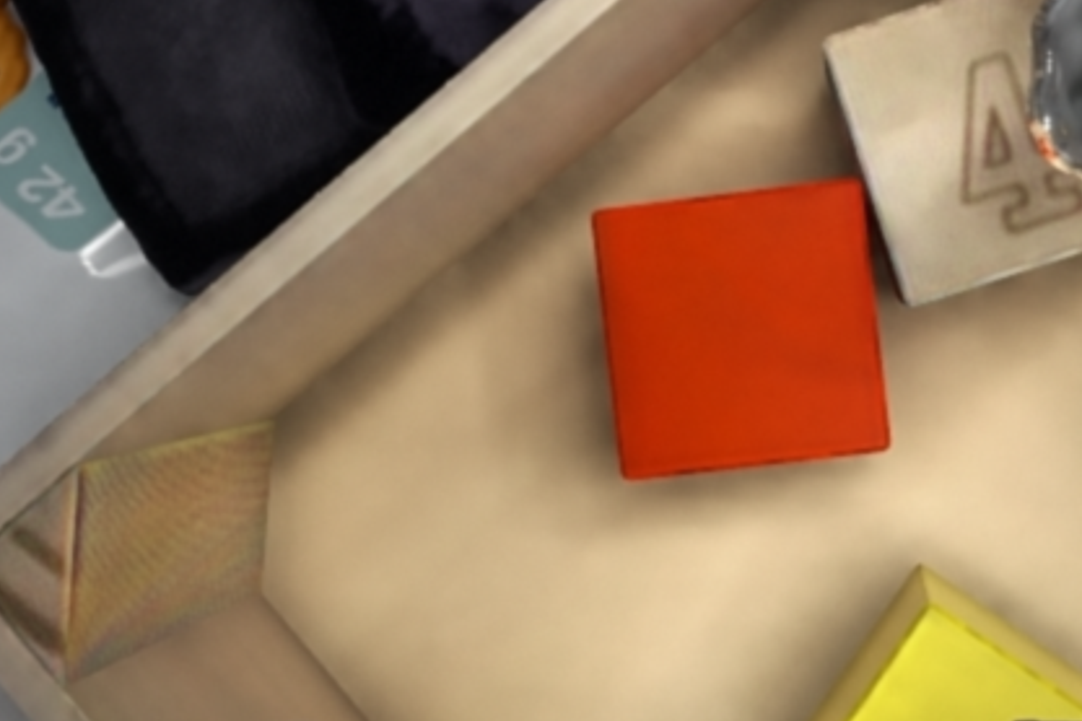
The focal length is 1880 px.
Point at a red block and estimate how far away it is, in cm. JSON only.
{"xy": [790, 317], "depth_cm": 19.6}
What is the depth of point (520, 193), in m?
0.217
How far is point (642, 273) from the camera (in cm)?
19.7
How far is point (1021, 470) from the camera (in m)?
0.223
